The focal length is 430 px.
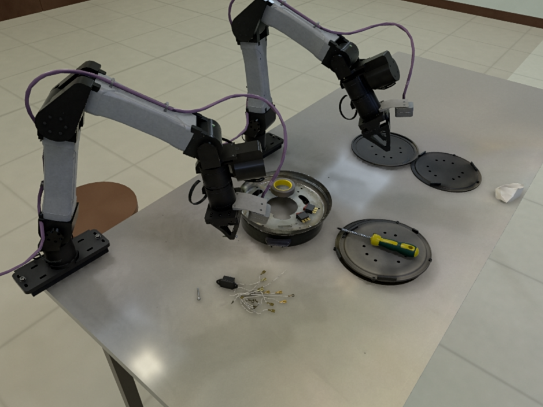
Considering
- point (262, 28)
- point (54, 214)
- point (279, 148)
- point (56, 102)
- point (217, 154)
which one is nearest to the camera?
point (56, 102)

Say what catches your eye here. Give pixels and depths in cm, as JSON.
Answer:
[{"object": "white tissue", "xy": [508, 193], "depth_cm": 119.7}, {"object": "dark round lid", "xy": [458, 178], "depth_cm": 128.0}, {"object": "round housing", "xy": [266, 237], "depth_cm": 103.1}]

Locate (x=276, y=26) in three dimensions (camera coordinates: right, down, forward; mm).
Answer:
(12, -424, 1026)

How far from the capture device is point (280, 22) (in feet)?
3.334

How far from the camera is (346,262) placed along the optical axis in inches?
39.40

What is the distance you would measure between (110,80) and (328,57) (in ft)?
1.687

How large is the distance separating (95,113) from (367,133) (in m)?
0.633

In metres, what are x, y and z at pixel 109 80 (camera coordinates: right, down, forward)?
(-0.267, -0.202, 0.703)

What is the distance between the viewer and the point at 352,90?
1.033 m

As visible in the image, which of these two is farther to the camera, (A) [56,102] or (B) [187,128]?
(B) [187,128]

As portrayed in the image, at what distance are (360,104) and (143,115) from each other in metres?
0.545

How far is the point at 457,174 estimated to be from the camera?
1.294 metres

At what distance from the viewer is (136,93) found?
72.2 cm

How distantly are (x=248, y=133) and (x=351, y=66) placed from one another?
36.1 cm

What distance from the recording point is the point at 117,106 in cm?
71.0

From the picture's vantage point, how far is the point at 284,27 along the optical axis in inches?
40.19

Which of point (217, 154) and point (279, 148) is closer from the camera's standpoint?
point (217, 154)

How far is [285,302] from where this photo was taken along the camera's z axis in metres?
0.927
